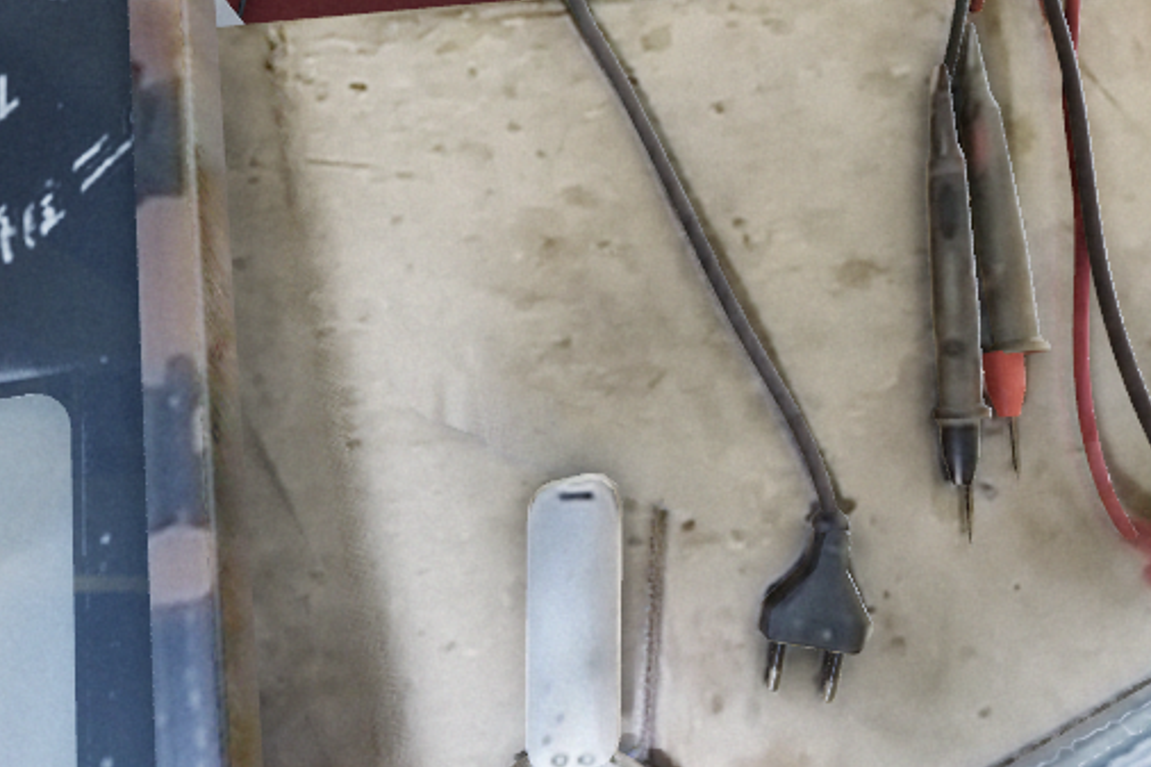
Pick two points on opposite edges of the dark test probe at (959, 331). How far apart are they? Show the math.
Real span ≈ 14.7 cm
Opposite edges: (949, 82), (967, 523)
Apparent span = sqrt((967 - 949)^2 + (523 - 82)^2) = 441 px
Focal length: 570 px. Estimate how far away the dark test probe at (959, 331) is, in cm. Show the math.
Distance from the camera = focal length * real span / apparent span = 570 * 14.7 / 441 = 19.0 cm
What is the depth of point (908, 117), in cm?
19.8
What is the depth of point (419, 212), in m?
0.198
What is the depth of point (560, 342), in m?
0.197
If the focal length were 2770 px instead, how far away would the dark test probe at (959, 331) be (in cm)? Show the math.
Distance from the camera = focal length * real span / apparent span = 2770 * 14.7 / 441 = 92.3 cm
